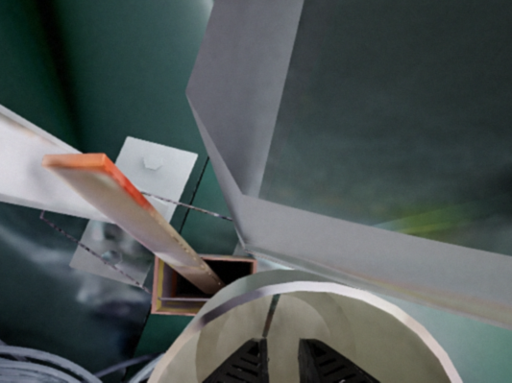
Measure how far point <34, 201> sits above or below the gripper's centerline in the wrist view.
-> up 5mm
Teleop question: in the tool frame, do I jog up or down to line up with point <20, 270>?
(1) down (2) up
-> 1
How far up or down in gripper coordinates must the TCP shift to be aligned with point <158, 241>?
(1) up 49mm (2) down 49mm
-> 2
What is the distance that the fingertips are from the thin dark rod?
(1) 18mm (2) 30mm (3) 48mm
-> 3
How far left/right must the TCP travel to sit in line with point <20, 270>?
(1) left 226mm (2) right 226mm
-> 1
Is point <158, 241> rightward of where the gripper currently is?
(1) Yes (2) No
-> 2
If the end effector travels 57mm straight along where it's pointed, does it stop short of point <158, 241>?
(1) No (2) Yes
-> 2
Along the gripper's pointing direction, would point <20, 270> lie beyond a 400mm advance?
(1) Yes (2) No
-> 2
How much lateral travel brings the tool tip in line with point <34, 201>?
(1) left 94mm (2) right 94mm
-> 1
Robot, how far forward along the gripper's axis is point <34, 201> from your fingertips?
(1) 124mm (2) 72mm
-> 2
